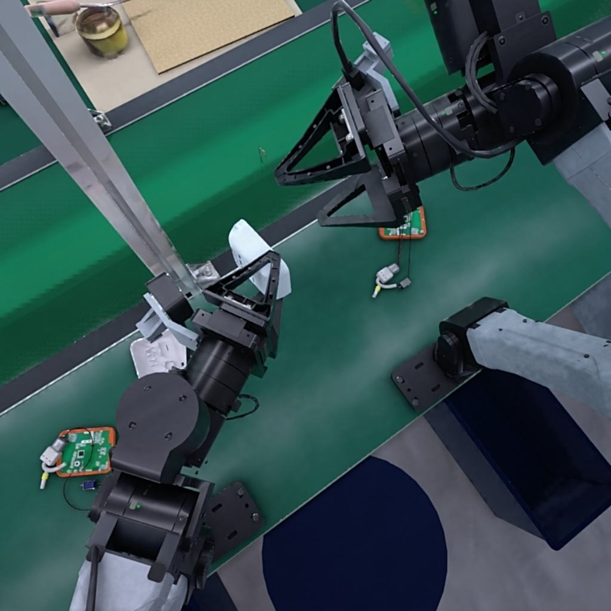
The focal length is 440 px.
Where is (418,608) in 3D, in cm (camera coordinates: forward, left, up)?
(84.6, -21.8, -58.3)

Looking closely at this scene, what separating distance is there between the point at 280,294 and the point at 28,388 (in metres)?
0.451

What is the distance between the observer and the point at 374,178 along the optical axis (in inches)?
17.42

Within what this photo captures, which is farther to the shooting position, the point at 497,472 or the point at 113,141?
the point at 497,472

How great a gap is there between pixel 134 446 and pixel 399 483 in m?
0.739

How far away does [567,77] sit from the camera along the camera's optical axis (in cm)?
25.6

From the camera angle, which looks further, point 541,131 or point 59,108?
point 59,108

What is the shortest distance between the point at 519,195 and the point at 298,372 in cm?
49.7

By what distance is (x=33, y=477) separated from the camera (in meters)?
0.620

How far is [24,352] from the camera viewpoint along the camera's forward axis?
67.6 centimetres

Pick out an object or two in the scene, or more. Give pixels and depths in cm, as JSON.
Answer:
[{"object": "metal frame pillar", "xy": [21, 76], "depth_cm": 28.0}, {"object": "green circuit board", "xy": [416, 227], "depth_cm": 73.8}, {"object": "beige board", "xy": [126, 78], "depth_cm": 82.9}]

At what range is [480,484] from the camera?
127.4 cm

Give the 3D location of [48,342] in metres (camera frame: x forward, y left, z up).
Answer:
(0.681, 0.398, -0.058)

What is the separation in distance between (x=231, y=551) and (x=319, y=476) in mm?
154

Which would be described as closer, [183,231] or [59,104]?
[59,104]

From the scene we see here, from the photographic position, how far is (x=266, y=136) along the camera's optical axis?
2.623 feet

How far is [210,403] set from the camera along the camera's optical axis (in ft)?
1.255

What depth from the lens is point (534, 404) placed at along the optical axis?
1.219 metres
